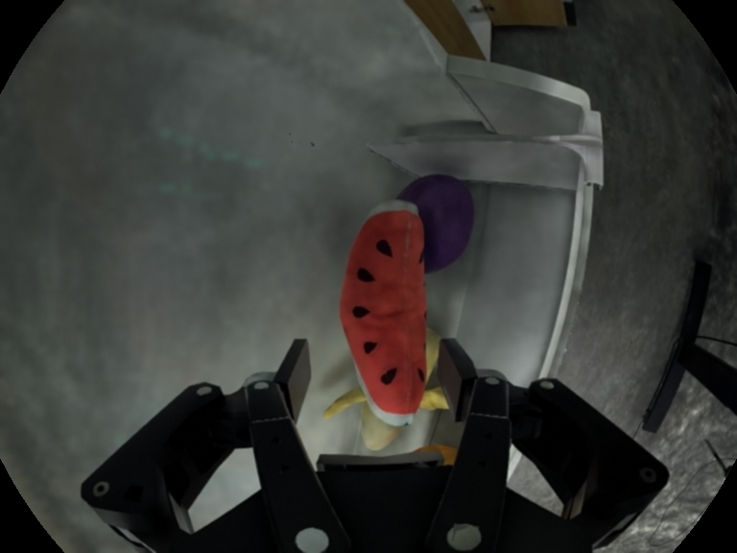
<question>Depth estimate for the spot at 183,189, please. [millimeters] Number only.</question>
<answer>125</answer>
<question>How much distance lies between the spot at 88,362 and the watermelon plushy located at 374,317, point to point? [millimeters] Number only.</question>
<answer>169</answer>
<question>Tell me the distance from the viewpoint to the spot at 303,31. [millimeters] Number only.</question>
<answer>120</answer>
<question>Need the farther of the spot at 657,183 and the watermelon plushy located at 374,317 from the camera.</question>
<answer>spot at 657,183</answer>
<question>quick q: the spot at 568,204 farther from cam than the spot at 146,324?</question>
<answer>yes</answer>
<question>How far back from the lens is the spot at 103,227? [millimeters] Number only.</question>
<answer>94</answer>
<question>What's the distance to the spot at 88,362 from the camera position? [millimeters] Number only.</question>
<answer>93</answer>
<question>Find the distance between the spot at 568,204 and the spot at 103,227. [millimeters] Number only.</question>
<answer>295</answer>
